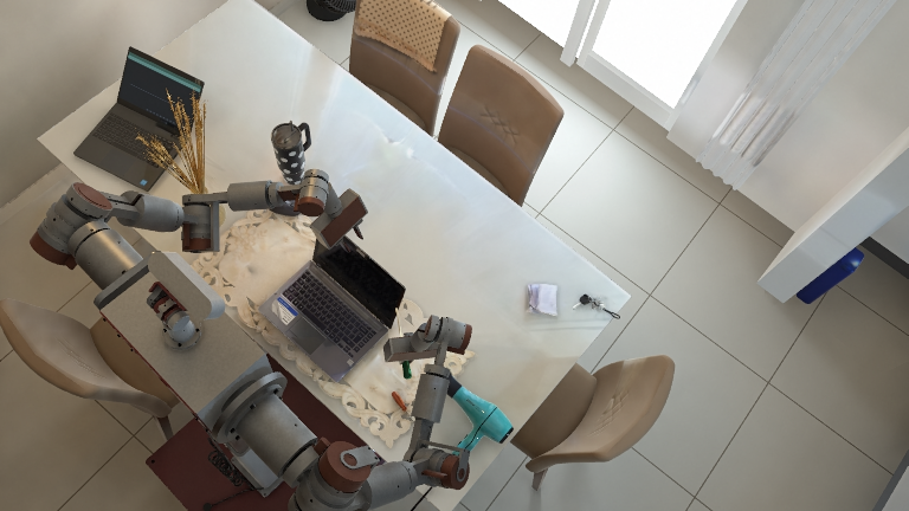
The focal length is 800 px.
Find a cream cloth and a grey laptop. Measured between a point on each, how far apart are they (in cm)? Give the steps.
Cream cloth: pixel (278, 247), depth ≈ 255.9 cm
Grey laptop: pixel (310, 310), depth ≈ 246.4 cm
Offset across the image ≈ 22.8 cm
Depth offset = 255.9 - 246.4 = 9.5 cm
Total distance = sqrt(offset across the image^2 + depth offset^2) = sqrt(22.8^2 + 9.5^2) = 24.7 cm
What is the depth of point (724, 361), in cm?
335.9
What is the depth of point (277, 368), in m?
2.853
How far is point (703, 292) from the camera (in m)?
3.484
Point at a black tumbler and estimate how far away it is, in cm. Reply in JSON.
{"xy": [296, 159], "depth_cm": 250.4}
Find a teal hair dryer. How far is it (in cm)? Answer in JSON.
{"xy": [485, 416], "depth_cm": 230.2}
